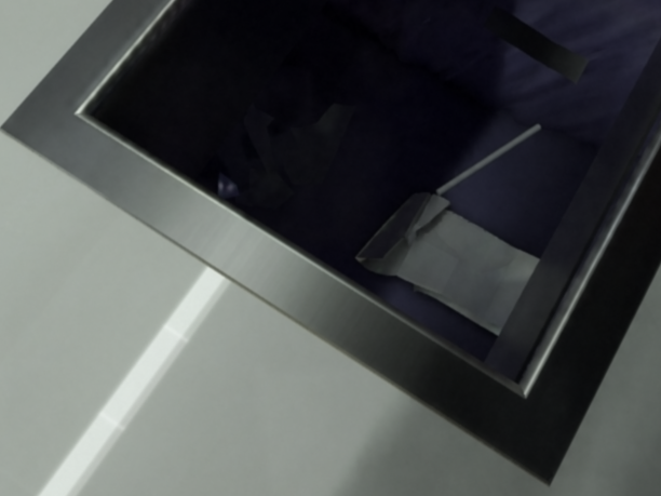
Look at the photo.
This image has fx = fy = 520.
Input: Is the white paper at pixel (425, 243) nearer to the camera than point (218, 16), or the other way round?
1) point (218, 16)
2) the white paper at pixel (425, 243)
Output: 1
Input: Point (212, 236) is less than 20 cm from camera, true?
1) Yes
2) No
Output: 1
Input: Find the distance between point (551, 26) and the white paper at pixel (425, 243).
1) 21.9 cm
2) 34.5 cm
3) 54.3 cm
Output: 1
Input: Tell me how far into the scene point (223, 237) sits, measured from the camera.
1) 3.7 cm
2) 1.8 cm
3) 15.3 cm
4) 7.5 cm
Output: 3
